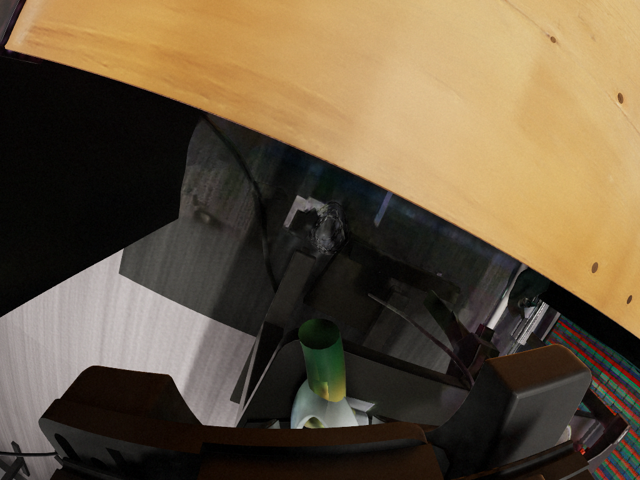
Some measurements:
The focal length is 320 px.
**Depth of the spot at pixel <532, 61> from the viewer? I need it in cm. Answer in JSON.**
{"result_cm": 14.4}

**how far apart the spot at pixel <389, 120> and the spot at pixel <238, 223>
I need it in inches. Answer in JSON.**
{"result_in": 36.7}

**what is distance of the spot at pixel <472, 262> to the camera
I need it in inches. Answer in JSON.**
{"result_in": 43.2}

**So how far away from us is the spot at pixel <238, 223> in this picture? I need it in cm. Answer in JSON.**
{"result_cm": 103.3}

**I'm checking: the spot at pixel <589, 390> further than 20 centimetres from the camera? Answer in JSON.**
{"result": true}

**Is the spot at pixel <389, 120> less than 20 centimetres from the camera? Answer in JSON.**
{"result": true}

